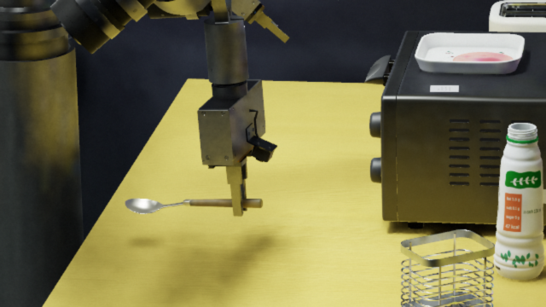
Q1. Give the depth of the wooden-handled spoon @ 138,208 relative to the camera.
A1. Its depth is about 9.3 feet.

Q2. Give the depth of the white drink bottle @ 520,232 relative to the camera.
A2. Its depth is about 8.8 feet.

Q3. Give the depth of the white square tray @ 442,48 relative to the camera.
A3. Its depth is about 9.9 feet.

